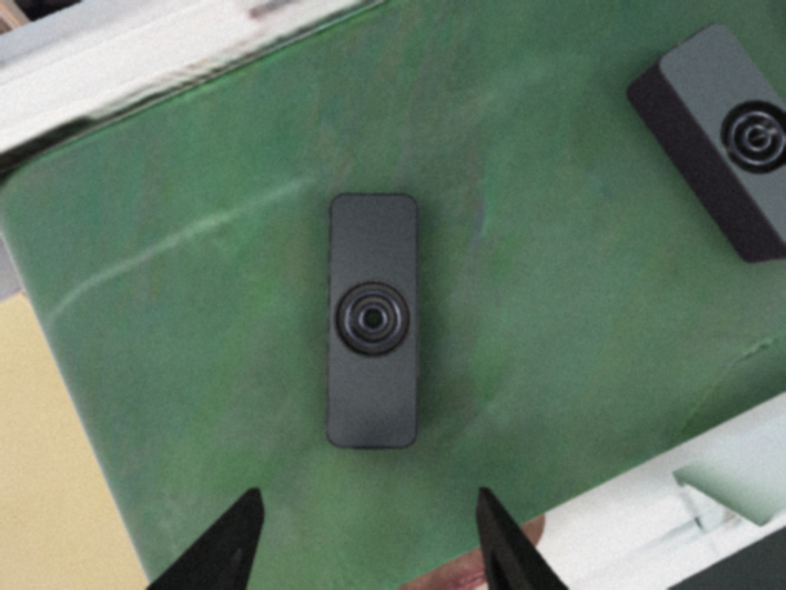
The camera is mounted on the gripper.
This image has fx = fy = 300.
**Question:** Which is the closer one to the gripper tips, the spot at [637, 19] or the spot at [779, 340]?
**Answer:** the spot at [779, 340]

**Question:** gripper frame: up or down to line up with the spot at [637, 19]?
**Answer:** up

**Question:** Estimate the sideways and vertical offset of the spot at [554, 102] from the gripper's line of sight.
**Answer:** right by 0.101 m and up by 0.141 m

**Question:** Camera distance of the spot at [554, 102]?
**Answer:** 0.174 m

